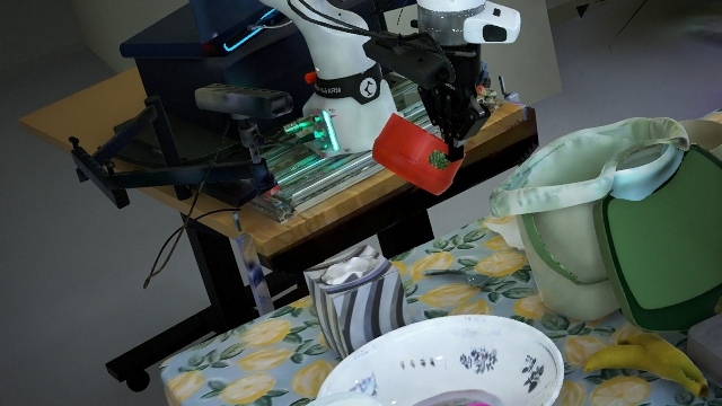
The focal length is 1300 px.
- depth of the point at column 605, row 261
a) 0.84 m b) 1.71 m
- b
- Report the depth value at the point at column 289, row 267.
a) 8.13 m b) 4.31 m c) 2.28 m d) 1.21 m
- c
- At what distance from the camera does the point at column 192, row 178 appear?
a) 1.20 m b) 1.93 m c) 0.47 m d) 0.75 m
- b
- Find the depth of the bananas at pixel column 637, row 352.
a) 1.06 m b) 2.81 m c) 1.72 m
- c
- What's the straight distance from the red cylinder at pixel column 403, row 148 over to the steel spoon at pixel column 476, row 282?
a) 0.37 m b) 0.26 m
- a
- what is distance between the container at pixel column 558, row 175 and the point at column 605, row 261
a) 0.24 m b) 0.40 m
- a
